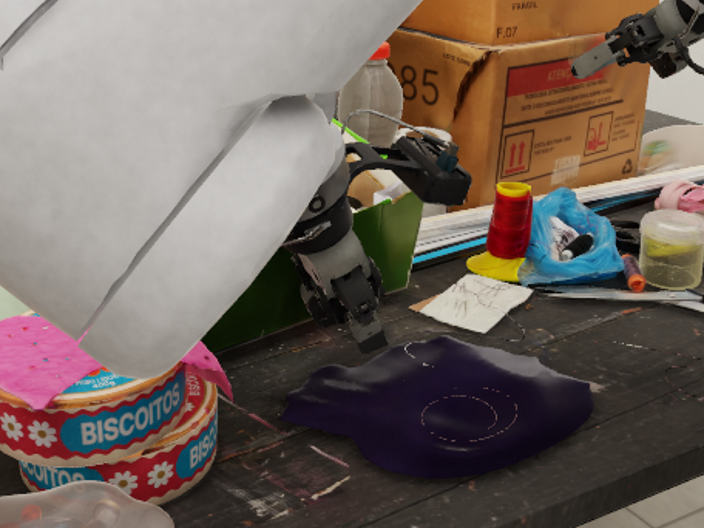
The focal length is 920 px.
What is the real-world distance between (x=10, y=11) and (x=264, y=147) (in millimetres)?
72

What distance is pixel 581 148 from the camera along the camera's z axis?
44.00 inches

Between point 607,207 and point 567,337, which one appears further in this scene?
point 607,207

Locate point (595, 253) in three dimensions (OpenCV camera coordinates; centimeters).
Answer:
(24.0, -1.1, 93.0)

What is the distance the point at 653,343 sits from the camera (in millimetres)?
820

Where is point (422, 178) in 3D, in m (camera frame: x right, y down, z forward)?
(0.051, -0.063, 0.674)

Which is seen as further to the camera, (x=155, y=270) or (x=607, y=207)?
(x=607, y=207)

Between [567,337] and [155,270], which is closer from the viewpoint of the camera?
[155,270]

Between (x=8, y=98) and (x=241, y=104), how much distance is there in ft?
0.188

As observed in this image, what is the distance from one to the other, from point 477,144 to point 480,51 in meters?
0.104

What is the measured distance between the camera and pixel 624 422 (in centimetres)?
70.4

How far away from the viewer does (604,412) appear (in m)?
0.715

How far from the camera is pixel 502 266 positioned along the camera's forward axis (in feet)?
3.041

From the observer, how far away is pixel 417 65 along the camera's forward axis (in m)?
1.040

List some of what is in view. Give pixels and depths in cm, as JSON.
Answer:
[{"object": "blue plastic bag", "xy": [568, 206], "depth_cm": 99.9}, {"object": "dark purple fabric", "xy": [439, 408], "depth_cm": 69.6}, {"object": "round printed tin", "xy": [142, 416], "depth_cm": 55.4}]

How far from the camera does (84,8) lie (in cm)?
21.8

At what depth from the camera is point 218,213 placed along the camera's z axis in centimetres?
22.7

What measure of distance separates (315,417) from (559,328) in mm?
272
